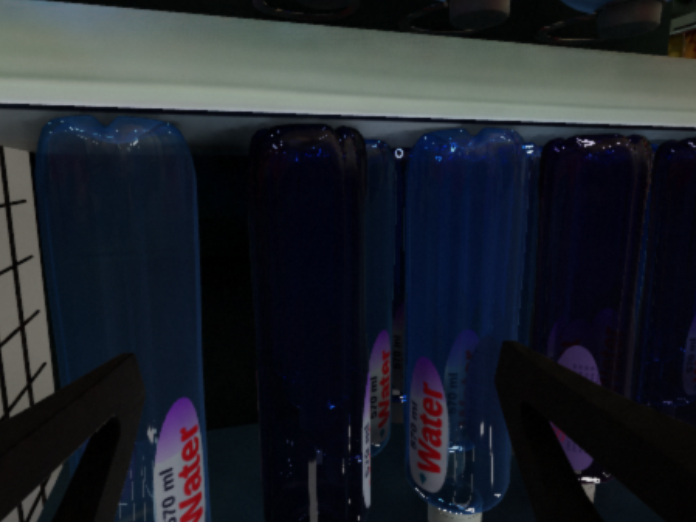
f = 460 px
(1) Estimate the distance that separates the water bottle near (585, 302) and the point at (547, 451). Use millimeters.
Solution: 193 mm.
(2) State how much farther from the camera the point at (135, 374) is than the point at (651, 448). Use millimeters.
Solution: 43 mm.
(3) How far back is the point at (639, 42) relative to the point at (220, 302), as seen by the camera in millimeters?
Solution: 107 mm.
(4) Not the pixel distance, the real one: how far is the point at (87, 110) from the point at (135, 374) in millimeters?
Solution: 113 mm.
